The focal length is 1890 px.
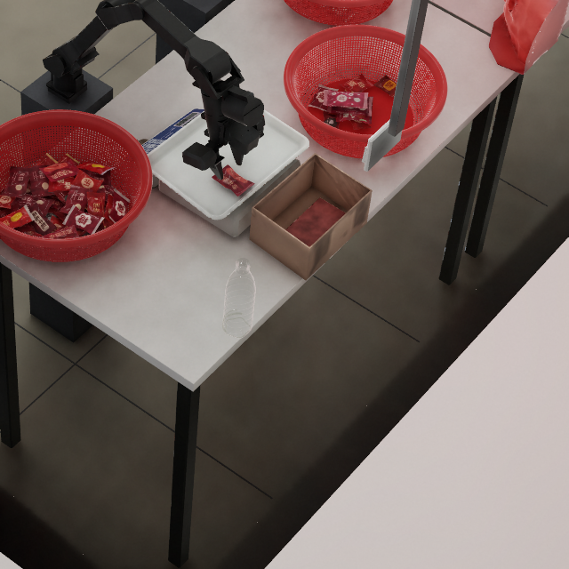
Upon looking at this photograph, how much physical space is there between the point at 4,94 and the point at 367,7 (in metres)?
1.314

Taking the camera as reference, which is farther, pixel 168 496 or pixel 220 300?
pixel 168 496

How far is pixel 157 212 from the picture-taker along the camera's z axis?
3854mm

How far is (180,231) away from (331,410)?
0.859m

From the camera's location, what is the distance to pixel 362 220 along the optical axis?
384.5cm

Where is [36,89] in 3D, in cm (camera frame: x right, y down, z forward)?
(-53.4, -41.9, 405.7)

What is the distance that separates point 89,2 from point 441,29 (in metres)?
1.440

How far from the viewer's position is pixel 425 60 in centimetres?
405.0

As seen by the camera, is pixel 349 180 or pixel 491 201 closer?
pixel 349 180

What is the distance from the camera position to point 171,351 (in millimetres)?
3626

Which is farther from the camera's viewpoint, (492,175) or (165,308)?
(492,175)

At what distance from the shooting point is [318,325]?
183.97 inches

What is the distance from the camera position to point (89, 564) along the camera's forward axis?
418.8cm

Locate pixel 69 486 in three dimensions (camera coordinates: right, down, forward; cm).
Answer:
(-49.0, 46.2, 431.5)

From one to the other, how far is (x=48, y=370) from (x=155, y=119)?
80.2 centimetres

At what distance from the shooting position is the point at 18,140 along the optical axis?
12.622 feet

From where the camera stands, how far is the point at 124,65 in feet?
17.103
